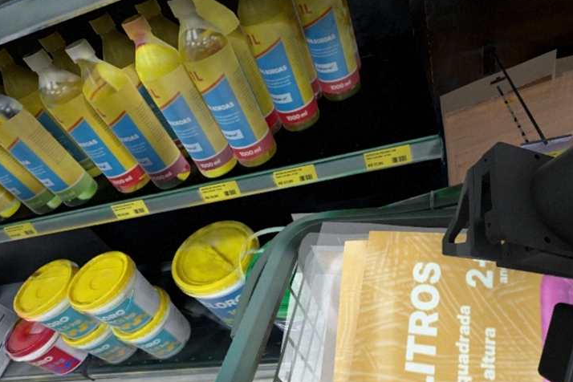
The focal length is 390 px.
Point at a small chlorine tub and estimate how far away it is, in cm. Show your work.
Location: (96, 293)
Edge pixels: (86, 263), (139, 330)
Span in pixels = √((139 - 86)² + (330 - 263)²) = 85 px
True span ≈ 25.2 cm
Depth = focal length × true span / span in pixels = 390 × 25.2 / 85 = 115.6 cm
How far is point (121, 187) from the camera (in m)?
0.787
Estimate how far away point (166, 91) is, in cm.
61.4
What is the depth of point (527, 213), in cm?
23.0
